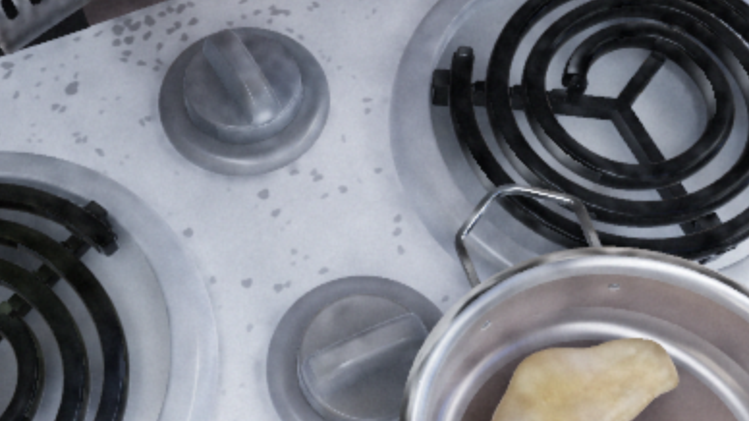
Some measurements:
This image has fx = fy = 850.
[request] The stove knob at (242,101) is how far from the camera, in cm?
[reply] 25.0 cm
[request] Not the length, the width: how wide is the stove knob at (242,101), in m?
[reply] 0.037 m
